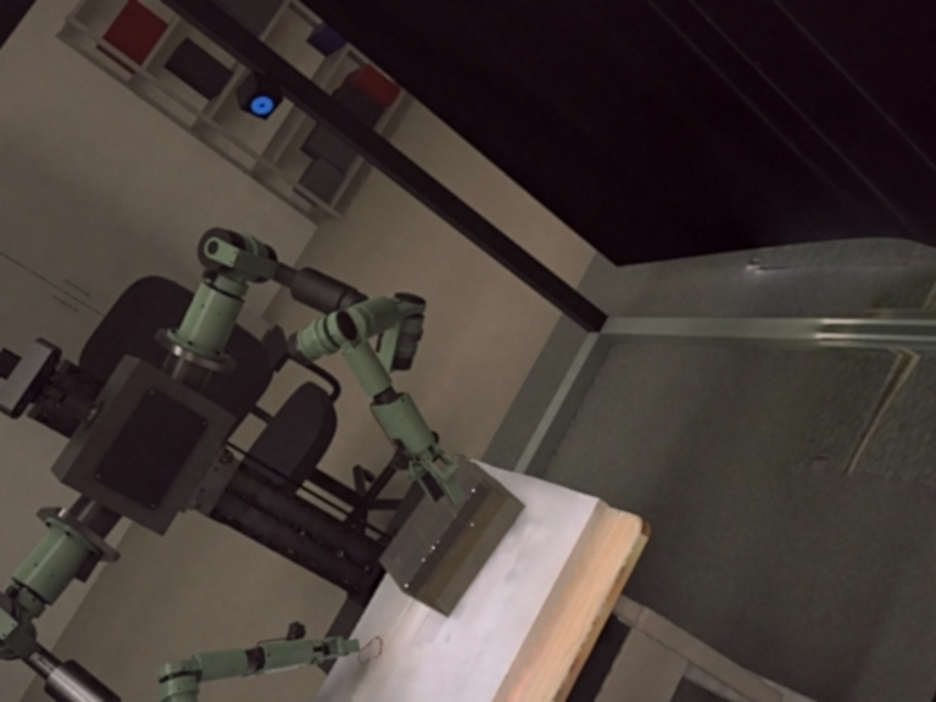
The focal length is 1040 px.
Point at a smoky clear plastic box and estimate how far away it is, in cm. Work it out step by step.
Location: (433, 575)
Edge pixels: (408, 595), (491, 476)
Apparent size = √((491 - 408)² + (595 - 476)²) = 145 px
True size ≈ 23.7 cm
Depth = focal length × true size / apparent size = 1040 × 23.7 / 145 = 170.0 cm
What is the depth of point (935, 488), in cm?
194.1
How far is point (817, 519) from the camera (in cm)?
211.7
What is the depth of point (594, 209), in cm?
283.4
